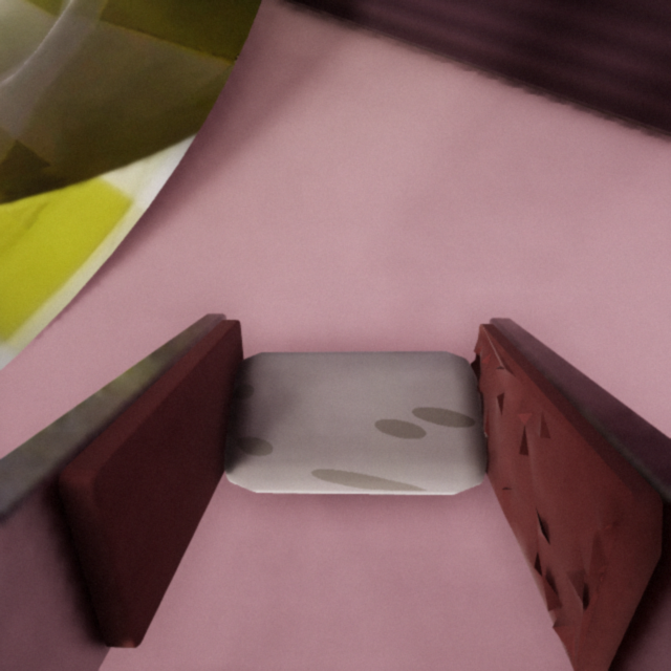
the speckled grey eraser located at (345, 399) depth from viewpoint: 2.6 inches.
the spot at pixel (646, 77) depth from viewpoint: 4.5 inches.
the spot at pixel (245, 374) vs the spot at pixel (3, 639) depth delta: 1.6 inches.
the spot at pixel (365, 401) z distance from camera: 2.6 inches.
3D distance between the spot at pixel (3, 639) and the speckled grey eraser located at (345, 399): 1.8 inches.
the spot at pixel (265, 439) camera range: 2.5 inches.
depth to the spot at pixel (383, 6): 5.7 inches.
